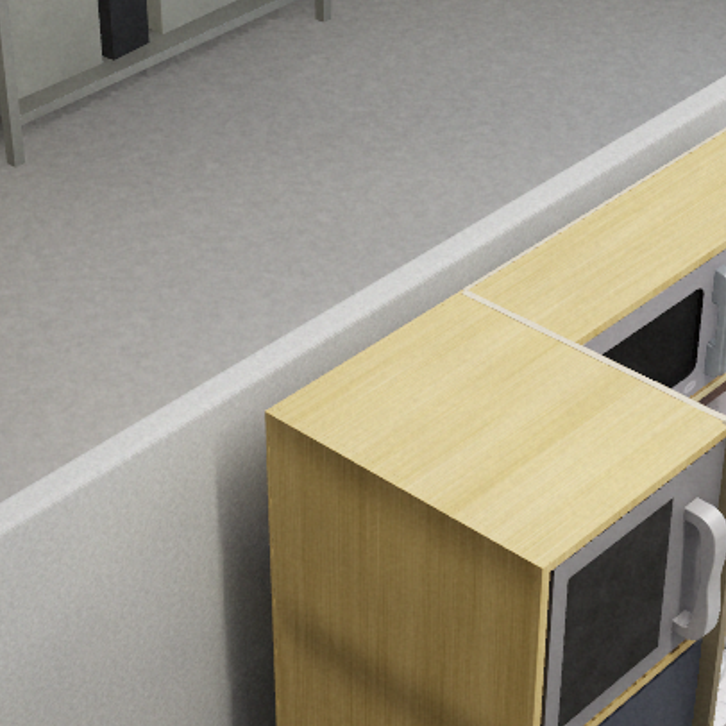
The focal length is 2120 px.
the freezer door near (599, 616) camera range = 2.1 meters.
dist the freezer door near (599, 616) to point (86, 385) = 2.1 meters.
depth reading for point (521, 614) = 2.1 meters.
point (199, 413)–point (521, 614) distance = 0.4 meters.
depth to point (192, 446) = 2.3 meters.
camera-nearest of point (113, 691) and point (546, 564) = Point (546, 564).
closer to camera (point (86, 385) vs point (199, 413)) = Point (199, 413).
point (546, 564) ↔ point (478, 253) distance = 0.6 meters.
